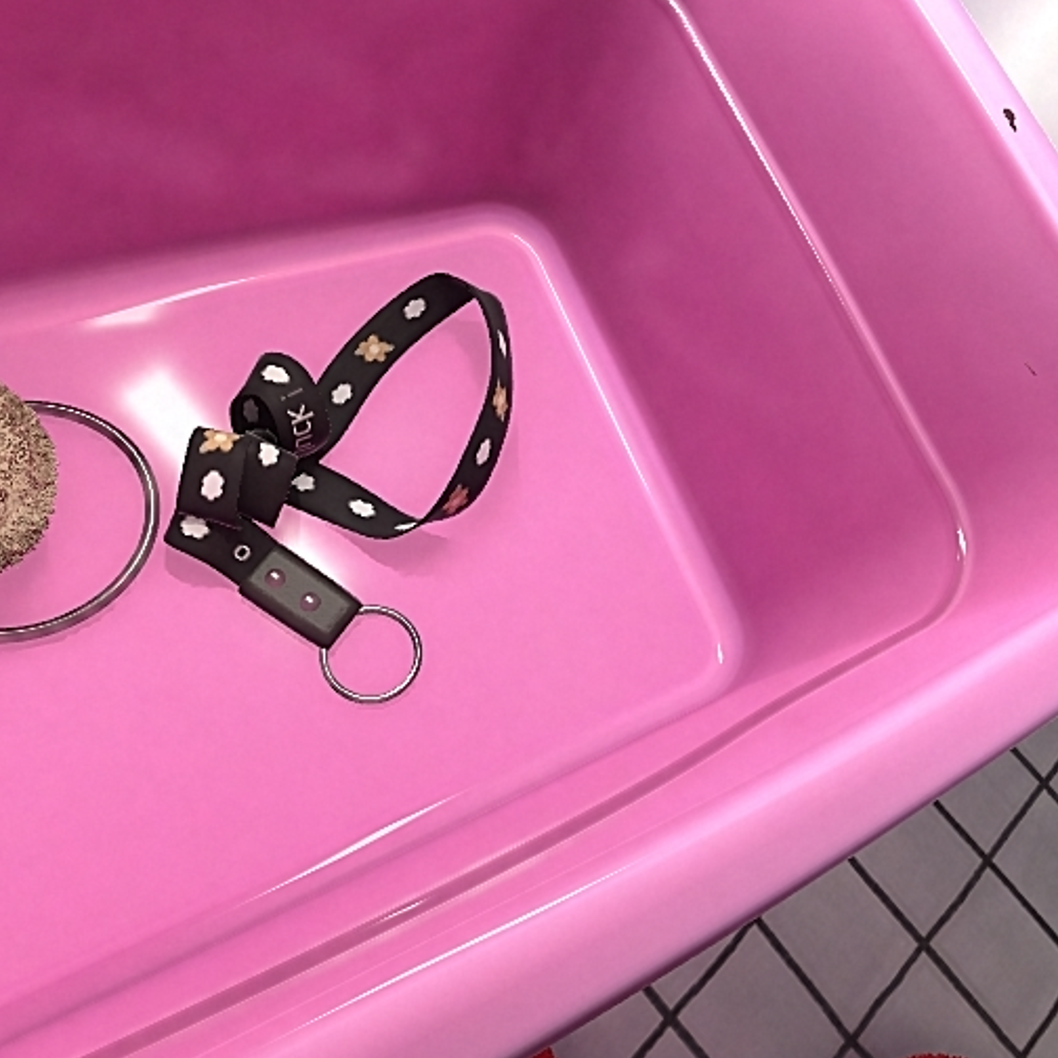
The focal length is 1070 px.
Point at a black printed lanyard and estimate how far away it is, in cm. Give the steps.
Position in the image: (313, 414)
Opposite edges: (231, 424), (463, 511)
Span in the image = √((463 - 231)² + (511 - 424)²) = 248 px
True span ≈ 7.6 cm
Distance from the camera = focal length × true span / span in the image = 1070 × 7.6 / 248 = 32.8 cm
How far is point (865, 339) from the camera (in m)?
0.285
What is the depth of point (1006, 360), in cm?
25.0
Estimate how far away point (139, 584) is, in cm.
31.1
